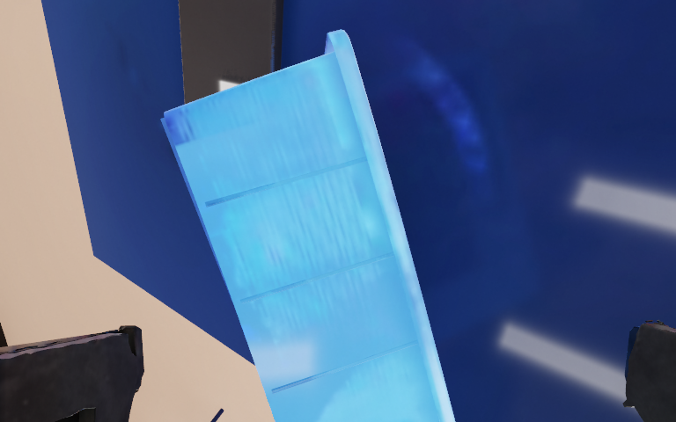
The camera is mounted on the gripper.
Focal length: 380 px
(1) What is the lateral distance, with direction, from the gripper tips to the blue plastic bin at pixel (309, 207)?
Solution: 0.6 inches left or so.
(2) What is the lateral distance, with direction, from the gripper tips to the spot at pixel (243, 44)?
Solution: 2.2 inches left or so.
(3) What is the lateral distance, with direction, from the gripper tips to the spot at pixel (312, 418)?
Solution: 0.6 inches left or so.
(4) What is the lateral distance, with direction, from the gripper tips to the spot at pixel (248, 89)?
Solution: 1.2 inches left or so.
(5) I'm the arm. In my wrist camera, how far is the blue plastic bin at pixel (309, 207) above or below where I'm pointing?
Solution: A correction of 0.8 inches up.
(6) What's the approach distance from the fingertips to the blue plastic bin at pixel (309, 207)?
Solution: Approximately 1.6 inches.
